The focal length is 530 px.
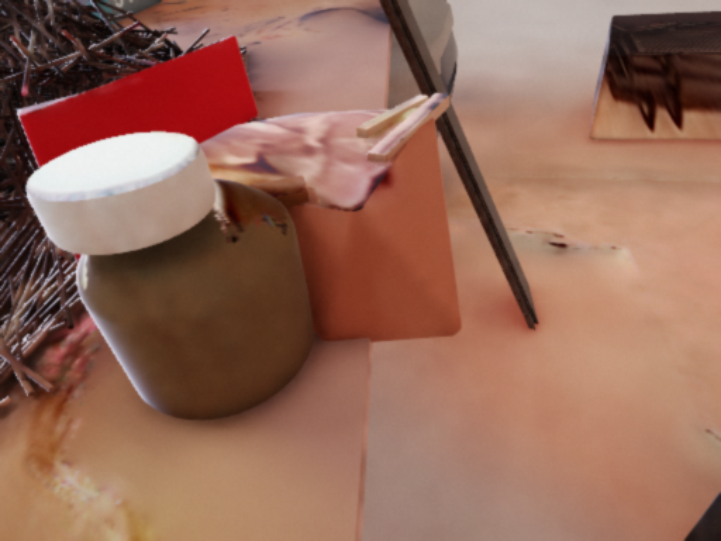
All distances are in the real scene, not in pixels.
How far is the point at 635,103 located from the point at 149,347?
1406 millimetres

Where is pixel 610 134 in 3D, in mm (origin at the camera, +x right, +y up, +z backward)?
(645, 351, -1369)

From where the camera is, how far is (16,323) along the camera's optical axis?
0.289m

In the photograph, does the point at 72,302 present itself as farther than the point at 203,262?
Yes

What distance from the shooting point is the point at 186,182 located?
191mm

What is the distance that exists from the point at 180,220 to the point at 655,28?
4.963 feet

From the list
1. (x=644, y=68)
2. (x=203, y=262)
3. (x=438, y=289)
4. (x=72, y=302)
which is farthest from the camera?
(x=644, y=68)

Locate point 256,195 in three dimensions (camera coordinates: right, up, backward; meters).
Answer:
(-0.045, 0.033, -0.233)

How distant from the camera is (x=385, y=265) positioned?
25.2 cm

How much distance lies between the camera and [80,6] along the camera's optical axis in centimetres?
49.3

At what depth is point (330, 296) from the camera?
25.8 cm

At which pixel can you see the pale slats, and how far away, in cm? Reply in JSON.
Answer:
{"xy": [400, 138], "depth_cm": 31.2}

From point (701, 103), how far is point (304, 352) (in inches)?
55.06

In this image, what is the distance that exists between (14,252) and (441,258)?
266 mm

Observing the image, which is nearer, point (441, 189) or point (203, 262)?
point (203, 262)

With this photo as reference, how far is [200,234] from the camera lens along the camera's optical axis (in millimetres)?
210

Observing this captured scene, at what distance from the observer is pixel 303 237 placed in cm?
25.6

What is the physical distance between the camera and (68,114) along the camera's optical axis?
0.348 metres
